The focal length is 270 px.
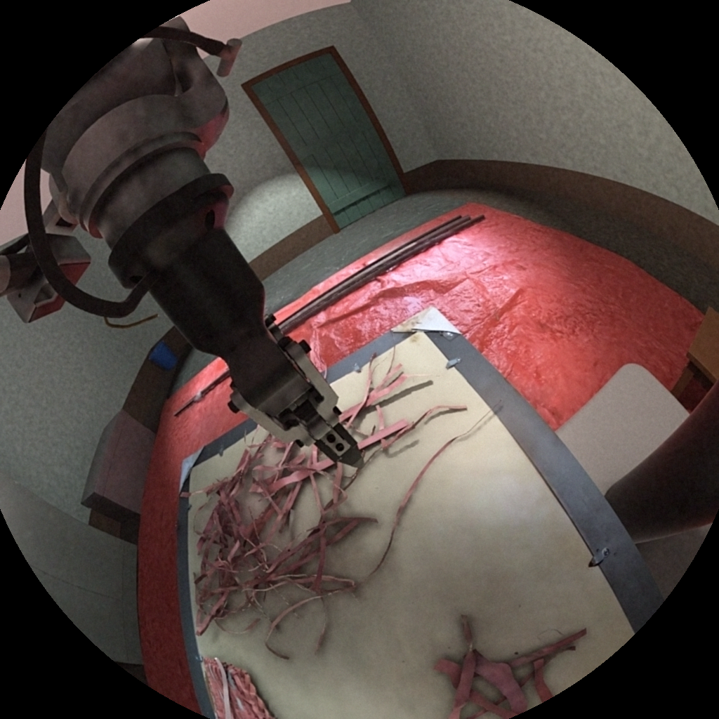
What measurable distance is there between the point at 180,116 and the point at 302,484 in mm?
376

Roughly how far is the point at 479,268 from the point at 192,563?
60.49 inches

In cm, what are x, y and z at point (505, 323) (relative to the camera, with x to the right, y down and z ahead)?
(58.6, -14.5, 96.4)

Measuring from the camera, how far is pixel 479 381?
30.6 cm

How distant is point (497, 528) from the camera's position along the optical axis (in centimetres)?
19.3

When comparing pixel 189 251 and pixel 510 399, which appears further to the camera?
pixel 510 399

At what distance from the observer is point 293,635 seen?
181mm

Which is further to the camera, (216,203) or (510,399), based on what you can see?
(510,399)

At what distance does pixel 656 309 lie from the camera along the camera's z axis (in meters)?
0.598

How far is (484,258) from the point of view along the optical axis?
4.209 feet

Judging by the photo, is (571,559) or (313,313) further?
(313,313)

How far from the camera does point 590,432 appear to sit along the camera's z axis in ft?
1.255

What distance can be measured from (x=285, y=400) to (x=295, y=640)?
0.304m

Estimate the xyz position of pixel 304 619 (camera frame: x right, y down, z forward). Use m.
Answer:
(-0.061, 0.290, 0.194)

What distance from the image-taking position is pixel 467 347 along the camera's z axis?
0.348 m

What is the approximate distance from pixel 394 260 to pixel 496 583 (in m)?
1.703

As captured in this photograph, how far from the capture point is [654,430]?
0.956 feet
